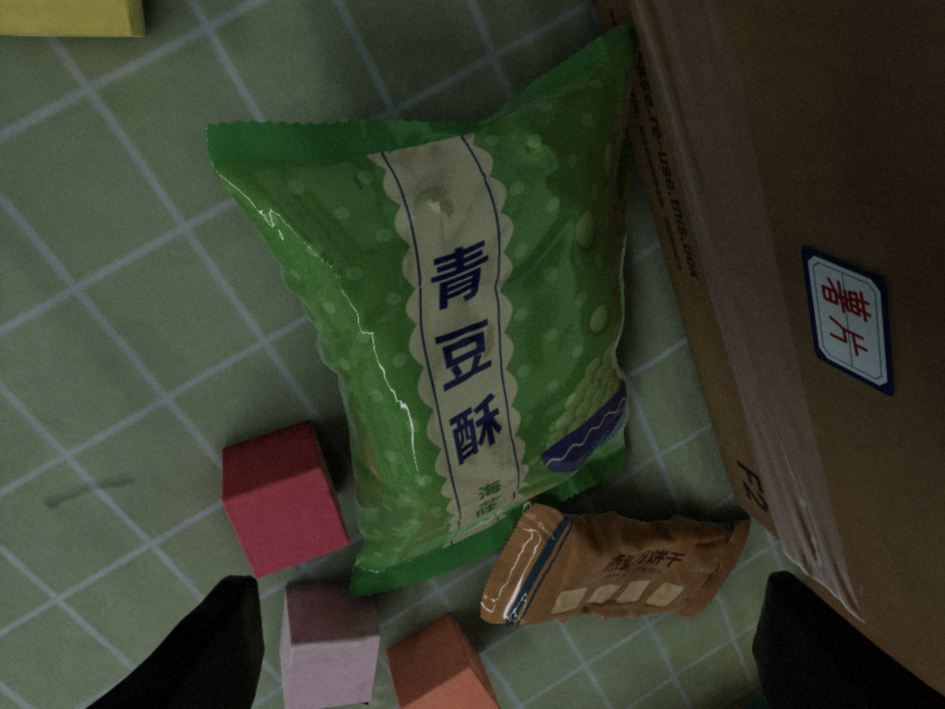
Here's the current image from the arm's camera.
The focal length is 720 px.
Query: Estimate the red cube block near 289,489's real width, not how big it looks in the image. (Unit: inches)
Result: roughly 1.4 inches
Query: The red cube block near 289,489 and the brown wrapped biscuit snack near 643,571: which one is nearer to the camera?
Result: the red cube block
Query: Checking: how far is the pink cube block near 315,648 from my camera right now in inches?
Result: roughly 10.9 inches
